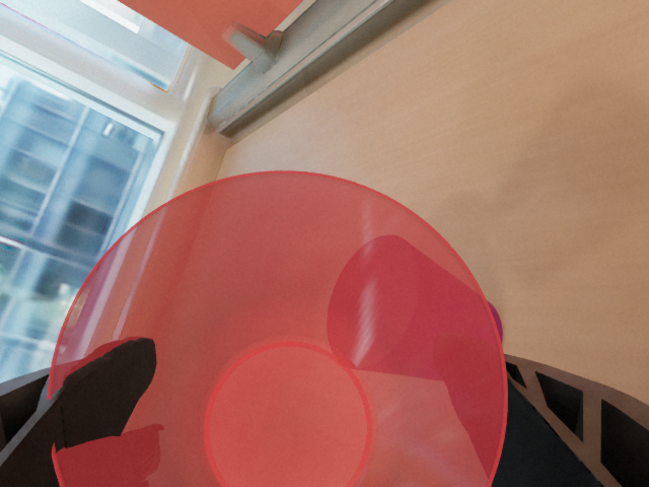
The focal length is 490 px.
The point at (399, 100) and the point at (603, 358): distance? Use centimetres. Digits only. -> 32.5
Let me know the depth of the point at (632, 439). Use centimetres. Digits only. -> 7.5
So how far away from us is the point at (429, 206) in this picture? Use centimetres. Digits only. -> 39.5
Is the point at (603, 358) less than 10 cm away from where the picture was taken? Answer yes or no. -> no
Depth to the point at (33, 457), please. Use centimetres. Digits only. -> 7.1
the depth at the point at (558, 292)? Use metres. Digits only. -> 0.277
